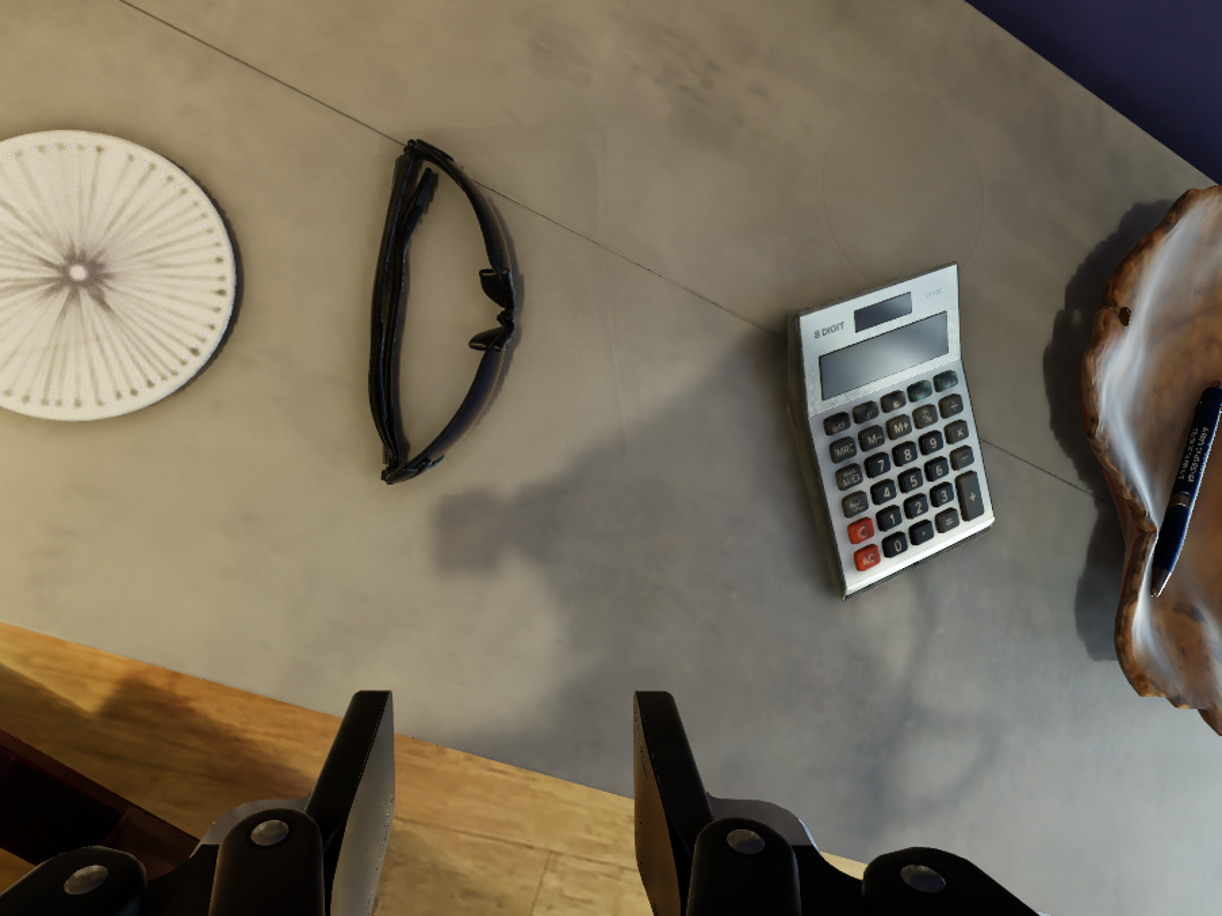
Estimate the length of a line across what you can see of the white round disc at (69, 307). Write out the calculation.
Actual size ≈ 10.3 cm
Edge pixels: (69, 129), (69, 420)
Size in pixels = 420 - 129 = 291 px
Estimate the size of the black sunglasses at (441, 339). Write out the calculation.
Actual size ≈ 11.9 cm
Edge pixels: (437, 463), (448, 155)
Size in pixels = √((448 - 437)² + (463 - 155)²) = 308 px
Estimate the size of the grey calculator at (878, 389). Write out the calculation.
Actual size ≈ 14.3 cm
Edge pixels: (864, 289), (906, 572)
Size in pixels = √((906 - 864)² + (572 - 289)²) = 286 px
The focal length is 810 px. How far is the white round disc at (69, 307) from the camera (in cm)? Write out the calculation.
Distance = focal length × actual size / size in pixels = 810 × 10.3 / 291 = 28.7 cm
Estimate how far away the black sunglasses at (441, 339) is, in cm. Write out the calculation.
Distance = focal length × actual size / size in pixels = 810 × 11.9 / 308 = 31.3 cm
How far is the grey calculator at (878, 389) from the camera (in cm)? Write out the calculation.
Distance = focal length × actual size / size in pixels = 810 × 14.3 / 286 = 40.5 cm
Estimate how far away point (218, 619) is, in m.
0.304
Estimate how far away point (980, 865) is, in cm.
42.1
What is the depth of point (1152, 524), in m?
0.406
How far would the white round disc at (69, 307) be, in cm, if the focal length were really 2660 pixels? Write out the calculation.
Distance = focal length × actual size / size in pixels = 2660 × 10.3 / 291 = 94.2 cm
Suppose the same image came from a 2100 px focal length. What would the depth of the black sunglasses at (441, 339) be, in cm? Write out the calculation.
Distance = focal length × actual size / size in pixels = 2100 × 11.9 / 308 = 81.1 cm
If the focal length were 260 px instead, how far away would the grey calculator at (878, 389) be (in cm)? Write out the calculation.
Distance = focal length × actual size / size in pixels = 260 × 14.3 / 286 = 13.0 cm
